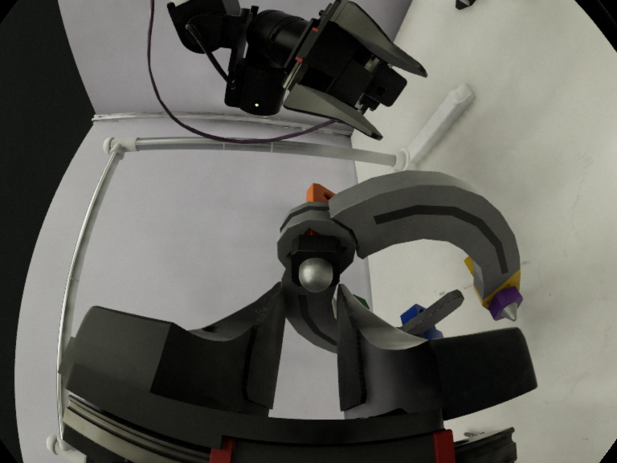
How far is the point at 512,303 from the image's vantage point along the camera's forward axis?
12.7 cm

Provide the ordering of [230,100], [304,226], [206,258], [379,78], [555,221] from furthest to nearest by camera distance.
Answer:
[206,258], [230,100], [379,78], [555,221], [304,226]

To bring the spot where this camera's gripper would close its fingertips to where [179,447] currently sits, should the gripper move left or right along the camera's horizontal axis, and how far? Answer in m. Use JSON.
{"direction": "left", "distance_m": 0.019}

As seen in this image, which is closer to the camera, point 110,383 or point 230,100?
point 110,383

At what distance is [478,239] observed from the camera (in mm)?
111

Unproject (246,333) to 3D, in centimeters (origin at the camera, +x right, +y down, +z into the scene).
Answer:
(-1.9, 3.2, 7.4)

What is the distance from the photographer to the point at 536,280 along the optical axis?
17.8cm

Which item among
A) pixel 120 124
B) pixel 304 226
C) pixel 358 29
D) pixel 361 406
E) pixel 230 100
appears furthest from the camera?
pixel 120 124

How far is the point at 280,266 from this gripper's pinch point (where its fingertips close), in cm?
43.2

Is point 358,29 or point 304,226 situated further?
point 358,29

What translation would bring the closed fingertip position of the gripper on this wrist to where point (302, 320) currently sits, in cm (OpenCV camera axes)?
(-0.4, 2.6, 0.5)

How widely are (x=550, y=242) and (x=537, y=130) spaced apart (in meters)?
0.115

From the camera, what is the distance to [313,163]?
0.728 meters

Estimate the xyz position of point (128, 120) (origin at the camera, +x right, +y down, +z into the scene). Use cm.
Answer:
(-61.6, -38.0, 66.5)

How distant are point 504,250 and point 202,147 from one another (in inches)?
15.64

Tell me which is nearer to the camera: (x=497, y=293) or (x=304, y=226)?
(x=304, y=226)

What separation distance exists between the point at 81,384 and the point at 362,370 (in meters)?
0.073

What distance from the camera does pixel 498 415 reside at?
0.176 meters

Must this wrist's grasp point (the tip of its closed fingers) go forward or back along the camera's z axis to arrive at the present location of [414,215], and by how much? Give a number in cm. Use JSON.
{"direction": "back", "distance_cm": 3.7}

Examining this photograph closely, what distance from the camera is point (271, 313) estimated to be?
0.321 ft

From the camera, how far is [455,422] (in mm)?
234

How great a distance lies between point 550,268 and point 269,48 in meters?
0.344

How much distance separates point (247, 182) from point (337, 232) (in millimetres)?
581

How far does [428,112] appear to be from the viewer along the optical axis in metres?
0.374

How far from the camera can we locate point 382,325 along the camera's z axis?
82 mm

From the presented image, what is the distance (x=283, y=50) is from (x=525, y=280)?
12.83 inches

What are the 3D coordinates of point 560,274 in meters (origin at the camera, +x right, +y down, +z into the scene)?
(0.229, 0.039, 0.150)
